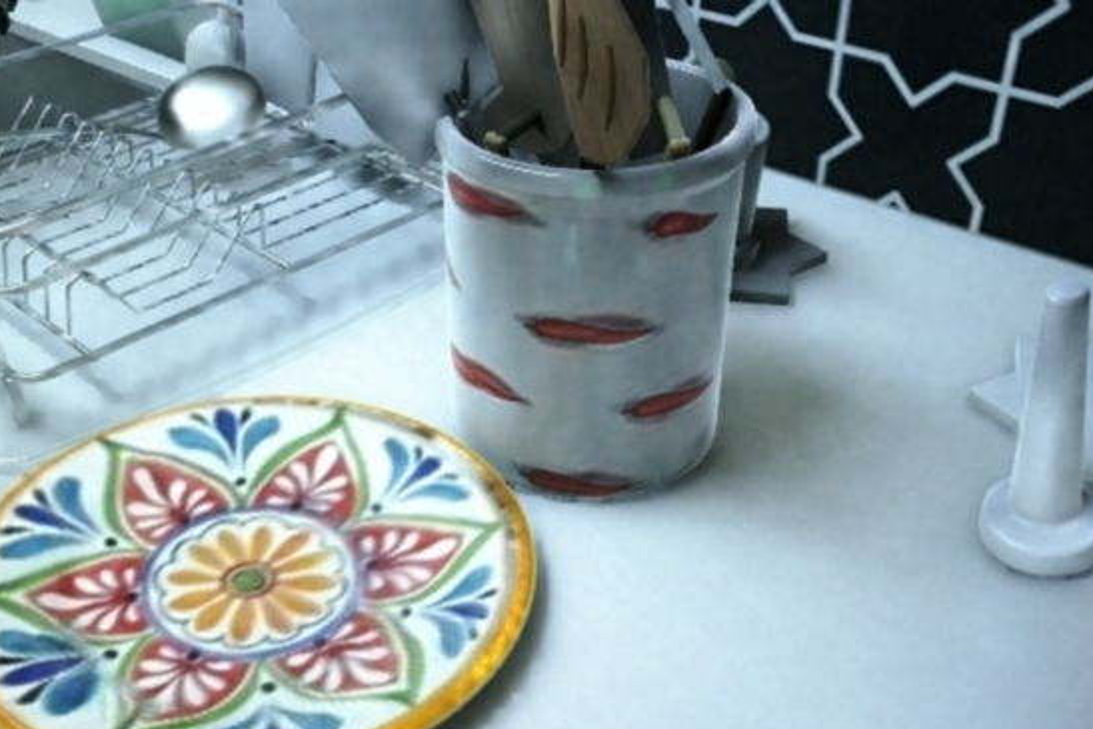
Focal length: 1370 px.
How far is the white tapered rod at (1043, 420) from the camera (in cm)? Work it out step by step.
True size ≈ 12.4 cm
Edges: (1043, 295), (1043, 577)
Size in the image = 577 − 295 = 282 px
Distance from the camera = focal length × true size / size in the image = 1370 × 12.4 / 282 = 60.2 cm
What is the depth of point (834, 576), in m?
0.61
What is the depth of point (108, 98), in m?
1.22
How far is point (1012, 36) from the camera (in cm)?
78.9
